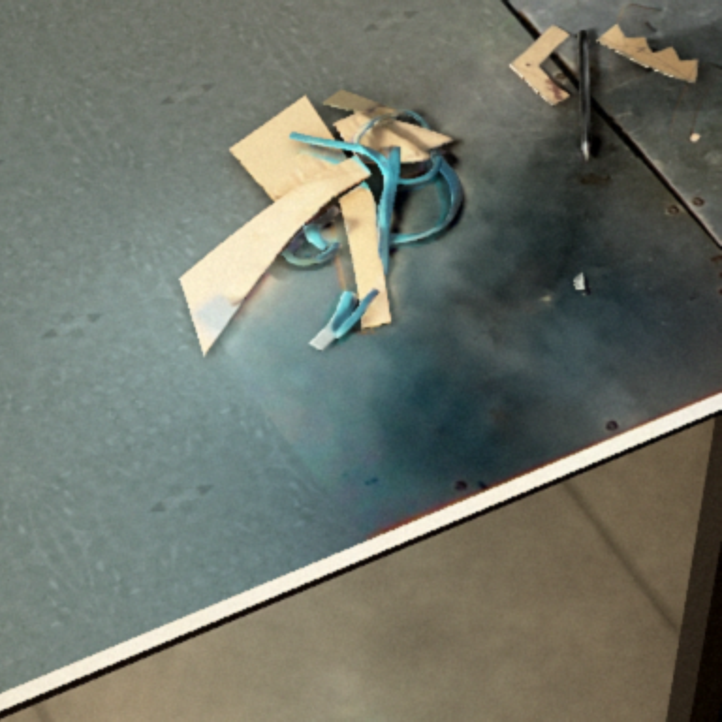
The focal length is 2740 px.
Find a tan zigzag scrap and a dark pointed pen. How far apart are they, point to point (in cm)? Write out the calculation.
Tan zigzag scrap: at (636, 46), depth ≈ 213.9 cm
Dark pointed pen: at (583, 89), depth ≈ 210.1 cm
Gap across the image ≈ 5.9 cm
Depth gap = 213.9 - 210.1 = 3.8 cm
Total distance = √(gap across the image² + depth gap²) = √(5.9² + 3.8²) = 7.0 cm
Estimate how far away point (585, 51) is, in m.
2.13
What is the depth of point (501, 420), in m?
1.89
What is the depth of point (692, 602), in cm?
218.3
